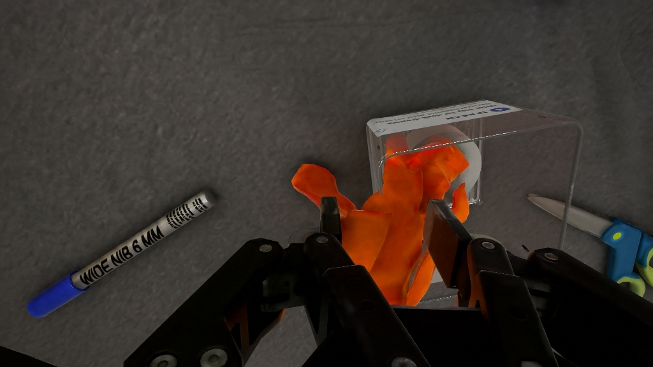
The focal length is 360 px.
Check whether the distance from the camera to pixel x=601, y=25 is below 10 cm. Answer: no
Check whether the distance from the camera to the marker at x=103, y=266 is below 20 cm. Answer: no
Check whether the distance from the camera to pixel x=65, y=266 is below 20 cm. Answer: no
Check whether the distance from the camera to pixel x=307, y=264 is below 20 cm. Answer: yes
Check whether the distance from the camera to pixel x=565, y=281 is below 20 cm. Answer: yes
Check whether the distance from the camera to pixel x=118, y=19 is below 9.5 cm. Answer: no
